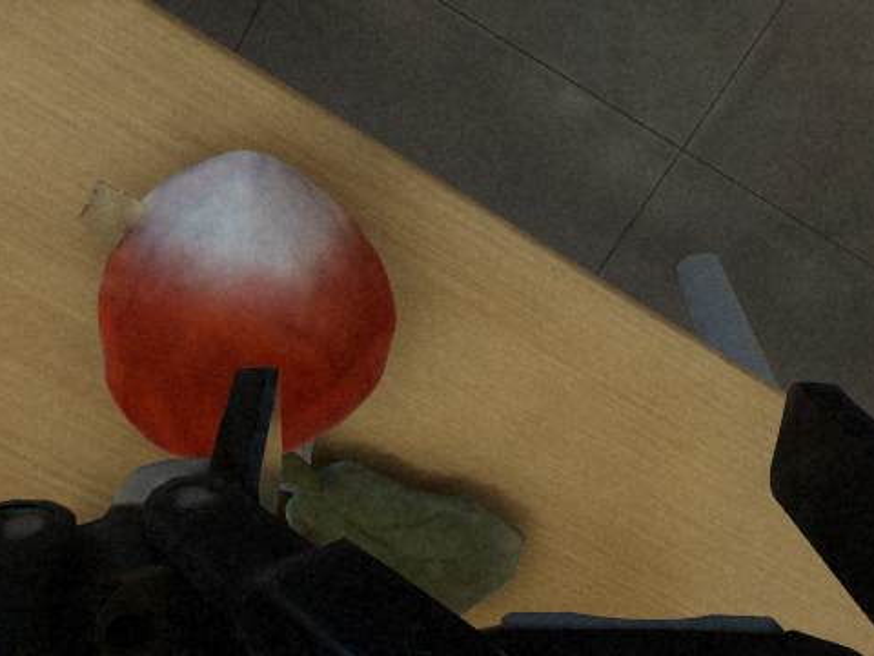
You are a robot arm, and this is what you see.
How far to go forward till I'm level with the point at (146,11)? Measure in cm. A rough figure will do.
12 centimeters along the approach axis.
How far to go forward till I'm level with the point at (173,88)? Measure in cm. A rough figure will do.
12 centimeters along the approach axis.
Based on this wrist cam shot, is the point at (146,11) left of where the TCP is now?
Yep
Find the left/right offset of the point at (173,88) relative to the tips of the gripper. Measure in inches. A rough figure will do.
That's 3 inches left.
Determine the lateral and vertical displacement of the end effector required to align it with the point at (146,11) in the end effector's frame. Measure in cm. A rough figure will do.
Shift 9 centimeters left and 6 centimeters up.
